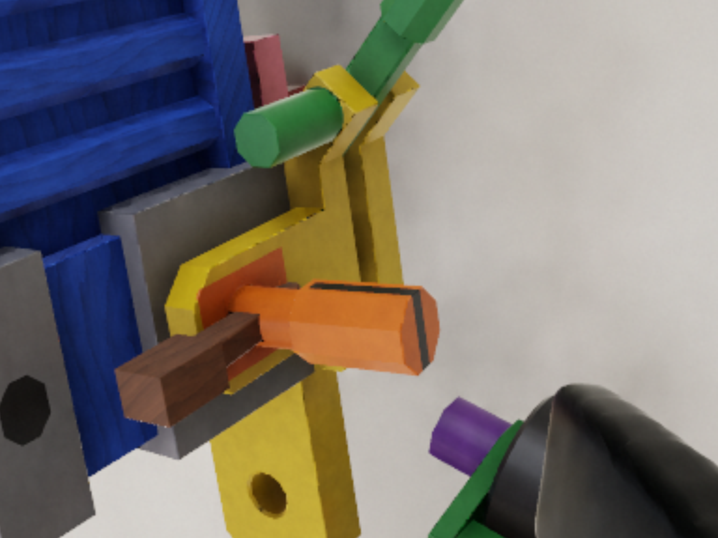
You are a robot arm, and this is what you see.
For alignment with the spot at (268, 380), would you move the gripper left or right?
Right
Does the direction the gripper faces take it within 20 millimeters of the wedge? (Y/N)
N
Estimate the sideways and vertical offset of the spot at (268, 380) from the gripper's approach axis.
10 millimeters right, 89 millimeters down
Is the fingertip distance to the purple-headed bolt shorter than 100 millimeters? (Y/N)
N
